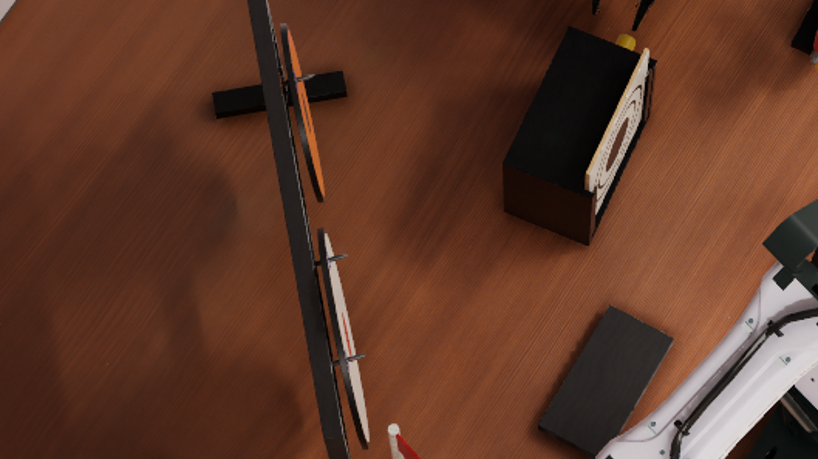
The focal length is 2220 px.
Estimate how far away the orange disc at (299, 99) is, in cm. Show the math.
Real size ≈ 14.0 cm
Endpoints: (283, 23), (321, 202)
Size in pixels = √((321 − 283)² + (202 − 23)²) = 183 px
Distance from the camera = focal length × real size ÷ size in pixels = 2220 × 14.0 ÷ 183 = 169.8 cm
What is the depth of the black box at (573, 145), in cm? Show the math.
Real size ≈ 16.3 cm
Endpoints: (536, 225), (620, 45)
Size in pixels = √((620 − 536)² + (225 − 45)²) = 199 px
Distance from the camera = focal length × real size ÷ size in pixels = 2220 × 16.3 ÷ 199 = 181.8 cm
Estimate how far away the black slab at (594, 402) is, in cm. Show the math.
Real size ≈ 12.3 cm
Endpoints: (569, 446), (643, 322)
Size in pixels = √((643 − 569)² + (446 − 322)²) = 144 px
Distance from the camera = focal length × real size ÷ size in pixels = 2220 × 12.3 ÷ 144 = 189.6 cm
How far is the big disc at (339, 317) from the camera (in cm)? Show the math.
Real size ≈ 16.8 cm
Endpoints: (321, 227), (365, 449)
Size in pixels = √((365 − 321)² + (449 − 227)²) = 226 px
Distance from the camera = focal length × real size ÷ size in pixels = 2220 × 16.8 ÷ 226 = 165.0 cm
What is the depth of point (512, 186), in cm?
180.1
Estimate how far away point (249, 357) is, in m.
1.82
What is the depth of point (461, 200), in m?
1.86
